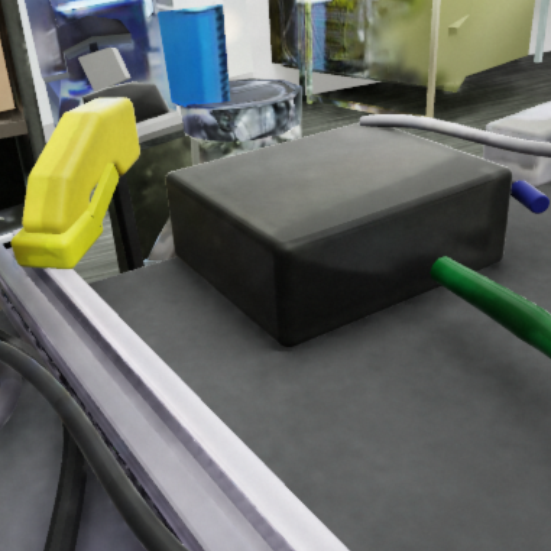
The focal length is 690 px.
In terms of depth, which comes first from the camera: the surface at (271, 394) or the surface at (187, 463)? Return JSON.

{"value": "surface at (187, 463)"}

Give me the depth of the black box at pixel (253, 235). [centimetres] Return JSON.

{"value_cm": 24.4}

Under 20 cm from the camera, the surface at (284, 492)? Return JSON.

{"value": true}

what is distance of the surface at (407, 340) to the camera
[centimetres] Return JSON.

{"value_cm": 25.5}

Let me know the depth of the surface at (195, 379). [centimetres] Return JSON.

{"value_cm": 24.0}

